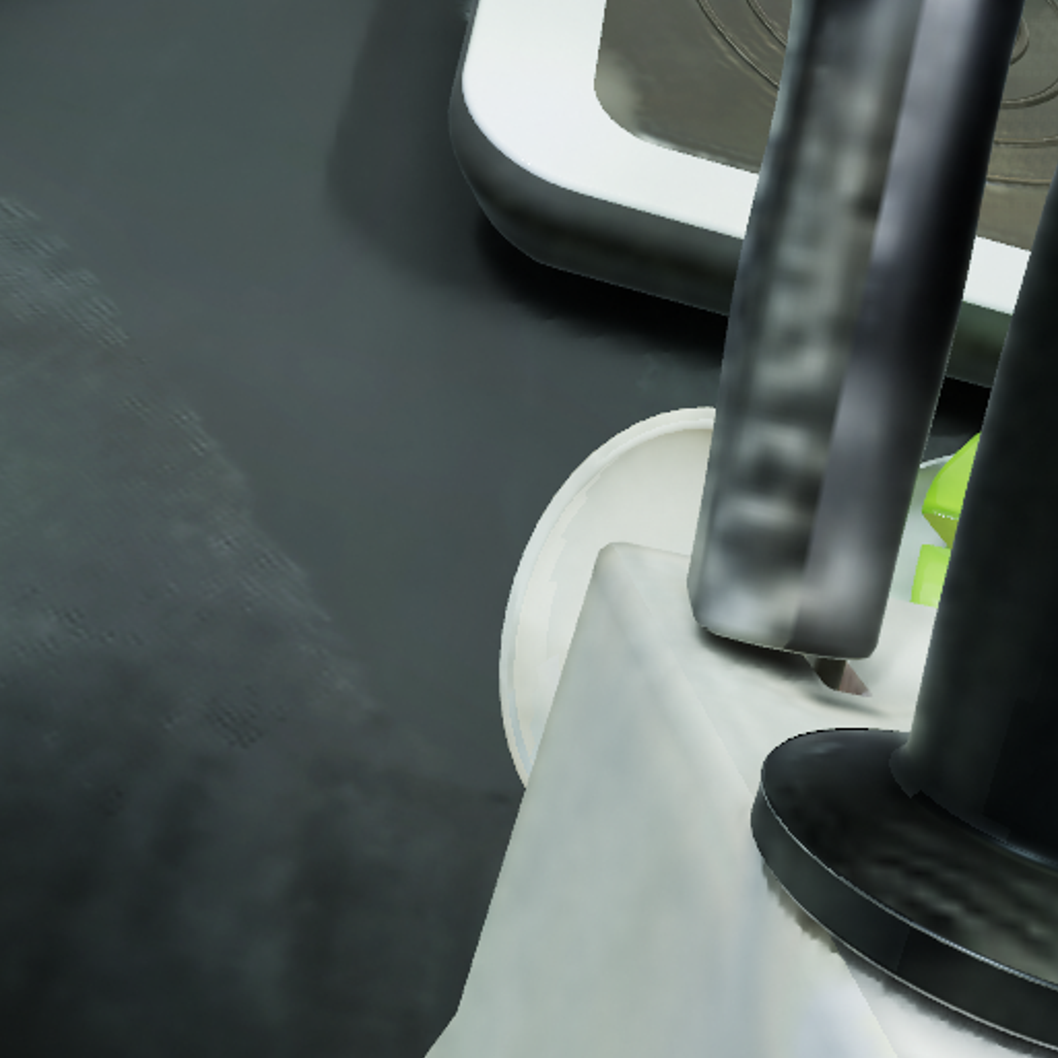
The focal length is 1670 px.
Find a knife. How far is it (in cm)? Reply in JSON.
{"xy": [805, 320], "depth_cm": 9.4}
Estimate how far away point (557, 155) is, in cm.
24.7
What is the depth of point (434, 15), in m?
0.316
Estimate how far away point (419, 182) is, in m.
0.286
